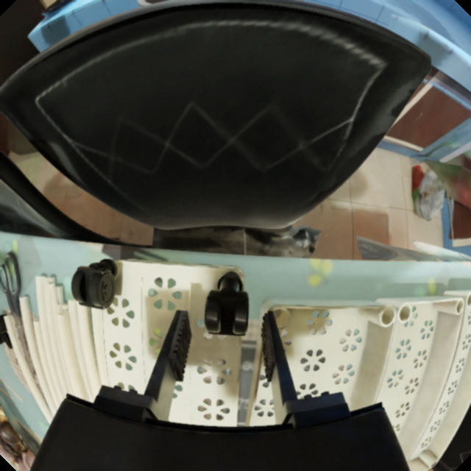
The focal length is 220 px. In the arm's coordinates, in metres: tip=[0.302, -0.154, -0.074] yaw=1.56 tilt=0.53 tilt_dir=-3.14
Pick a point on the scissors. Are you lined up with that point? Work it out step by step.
Scissors: at (14, 299)
Going straight down, the gripper lands at: (225, 322)
Offset right in the image ≈ -0.335 m
Offset up in the image ≈ -0.030 m, after correcting for the viewing angle (in raw pixels, the point is above the landing spot)
Image right, in the arm's axes = (cos(yaw), sin(yaw)) = (cos(1.56), sin(1.56)) = (0.011, 1.000)
Image up, in the arm's axes = (-sin(yaw), cos(yaw)) = (-1.000, 0.011)
Move = offset right × image right + offset up × image up = -0.335 × (0.011, 1.000) + (-0.030) × (-1.000, 0.011) = (0.026, -0.335) m
Target = tip + move = (0.302, -0.154) + (0.026, -0.335) = (0.328, -0.489) m
Length of the move = √(0.026² + (-0.335)²) = 0.336 m
Lined up (within 0.02 m)? 0.336 ≥ 0.02, so no
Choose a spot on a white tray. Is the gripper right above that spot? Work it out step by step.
White tray: at (452, 315)
Going straight down, the gripper lands at: (225, 322)
Offset right in the image ≈ 0.290 m
Offset up in the image ≈ -0.043 m, after correcting for the viewing angle (in raw pixels, the point is above the landing spot)
Image right, in the arm's axes = (cos(yaw), sin(yaw)) = (cos(1.56), sin(1.56)) = (0.011, 1.000)
Image up, in the arm's axes = (-sin(yaw), cos(yaw)) = (-1.000, 0.011)
Move = offset right × image right + offset up × image up = 0.290 × (0.011, 1.000) + (-0.043) × (-1.000, 0.011) = (0.046, 0.290) m
Target = tip + move = (0.302, -0.154) + (0.046, 0.290) = (0.348, 0.136) m
Length of the move = √(0.046² + 0.290²) = 0.294 m
Lined up (within 0.02 m)? 0.294 ≥ 0.02, so no
